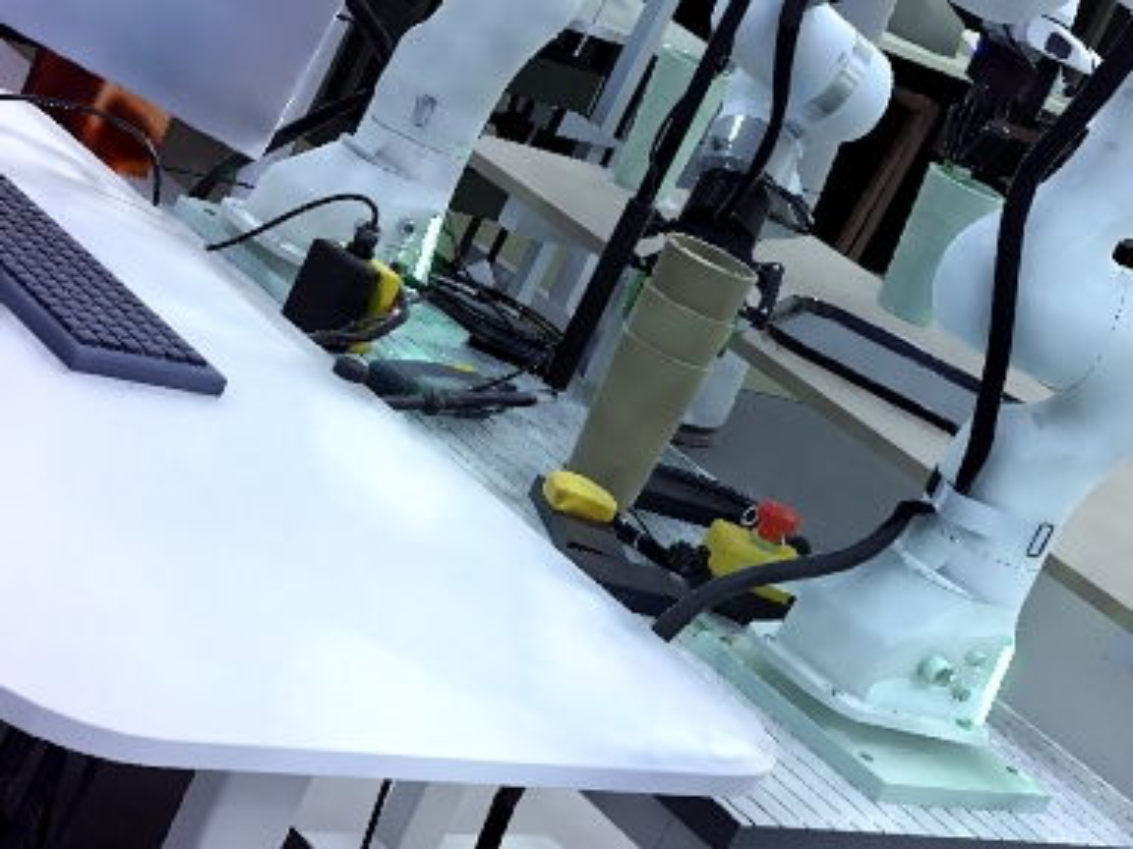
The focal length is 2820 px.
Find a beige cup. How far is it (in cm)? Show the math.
Location: (718, 299)
Endpoints: (658, 256), (746, 300)
Size in the image = √((746 − 658)² + (300 − 256)²) = 98 px
Actual size ≈ 8.6 cm
Distance from the camera = focal length × actual size ÷ size in the image = 2820 × 8.6 ÷ 98 = 247.5 cm
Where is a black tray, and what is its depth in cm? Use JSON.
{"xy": [948, 390], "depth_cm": 292.3}
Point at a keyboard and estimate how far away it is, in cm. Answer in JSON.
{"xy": [89, 334], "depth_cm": 202.6}
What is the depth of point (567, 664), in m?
1.904
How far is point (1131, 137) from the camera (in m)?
2.191
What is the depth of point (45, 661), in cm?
153.7
